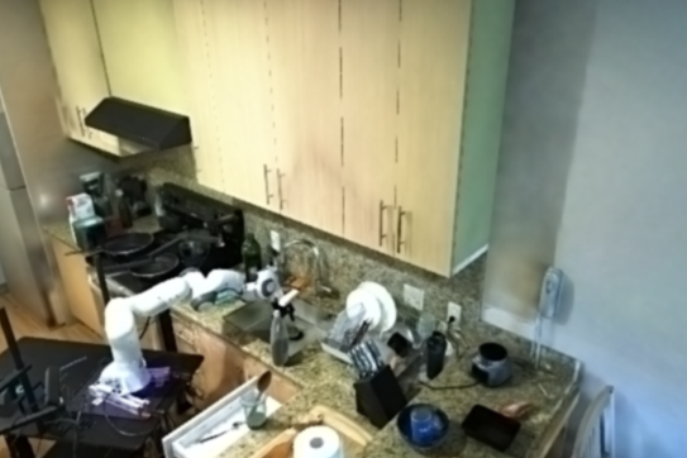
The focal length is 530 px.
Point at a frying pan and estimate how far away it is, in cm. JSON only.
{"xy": [138, 242], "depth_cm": 339.3}
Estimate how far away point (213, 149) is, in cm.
269.0
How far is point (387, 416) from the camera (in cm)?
203.0
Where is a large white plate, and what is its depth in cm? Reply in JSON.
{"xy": [385, 315], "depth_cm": 255.6}
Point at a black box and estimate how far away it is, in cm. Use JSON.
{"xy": [480, 423], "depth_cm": 196.9}
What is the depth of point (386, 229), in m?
2.14
